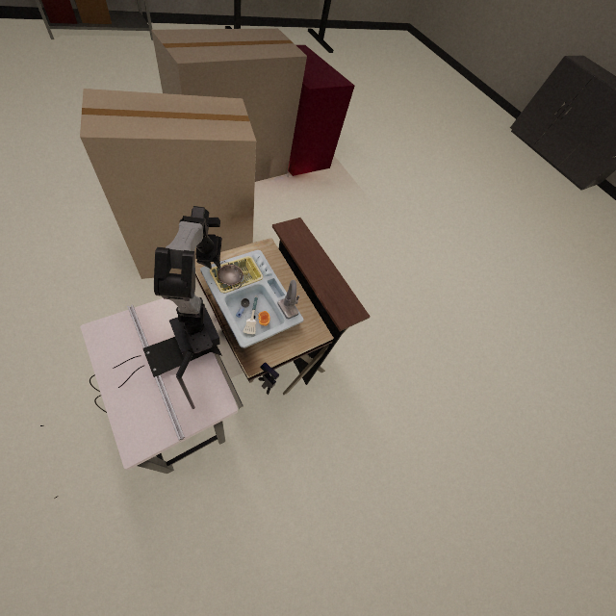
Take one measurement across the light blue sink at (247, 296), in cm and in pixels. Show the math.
True span ≈ 26.8 cm
Edges: (220, 309), (280, 282)
Apparent span = √((280 - 220)² + (309 - 282)²) = 66 px
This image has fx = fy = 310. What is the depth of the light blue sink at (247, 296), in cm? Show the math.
Distance = focal length × true span / apparent span = 310 × 26.8 / 66 = 125.9 cm
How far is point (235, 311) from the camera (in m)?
1.26
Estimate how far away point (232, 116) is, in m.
1.54
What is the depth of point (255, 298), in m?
1.29
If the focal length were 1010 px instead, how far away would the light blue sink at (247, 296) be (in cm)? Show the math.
Distance = focal length × true span / apparent span = 1010 × 26.8 / 66 = 410.1 cm
